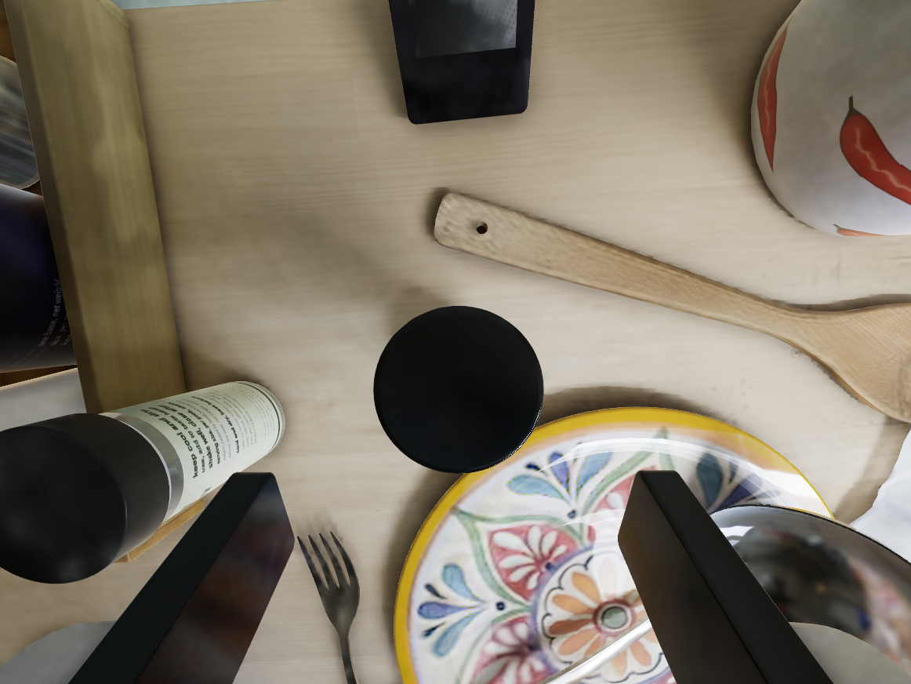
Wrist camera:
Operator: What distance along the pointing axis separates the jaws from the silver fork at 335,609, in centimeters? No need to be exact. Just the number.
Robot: 7
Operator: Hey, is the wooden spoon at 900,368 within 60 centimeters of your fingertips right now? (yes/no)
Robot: yes
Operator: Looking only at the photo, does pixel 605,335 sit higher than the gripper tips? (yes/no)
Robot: yes
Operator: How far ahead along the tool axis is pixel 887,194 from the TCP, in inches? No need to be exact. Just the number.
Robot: 4
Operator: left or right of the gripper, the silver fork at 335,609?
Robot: left
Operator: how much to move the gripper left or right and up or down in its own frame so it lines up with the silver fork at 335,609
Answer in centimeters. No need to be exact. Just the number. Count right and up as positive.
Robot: [-8, -18]
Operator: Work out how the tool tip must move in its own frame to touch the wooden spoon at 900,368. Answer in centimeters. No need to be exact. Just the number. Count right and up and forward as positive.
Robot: [24, -4, 12]
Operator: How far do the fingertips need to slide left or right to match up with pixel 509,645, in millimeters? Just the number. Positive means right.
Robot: 30
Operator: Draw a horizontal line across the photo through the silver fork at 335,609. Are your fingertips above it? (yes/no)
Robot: yes
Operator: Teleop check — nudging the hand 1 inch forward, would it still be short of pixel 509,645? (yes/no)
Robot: yes
